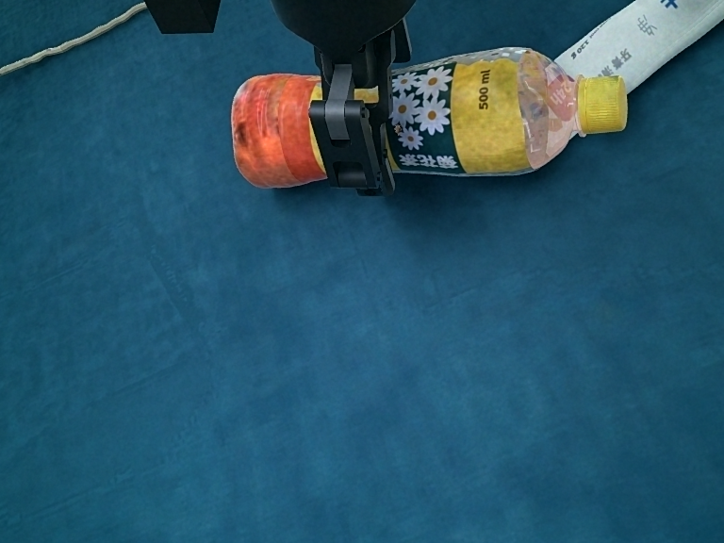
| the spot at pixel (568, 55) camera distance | 23 inches |
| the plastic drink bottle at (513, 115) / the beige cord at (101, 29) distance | 15 inches |
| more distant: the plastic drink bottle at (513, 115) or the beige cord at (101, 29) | the beige cord |
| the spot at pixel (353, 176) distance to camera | 20 inches |
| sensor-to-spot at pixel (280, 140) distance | 23 inches |
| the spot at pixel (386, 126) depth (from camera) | 22 inches |
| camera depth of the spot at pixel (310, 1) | 18 inches |
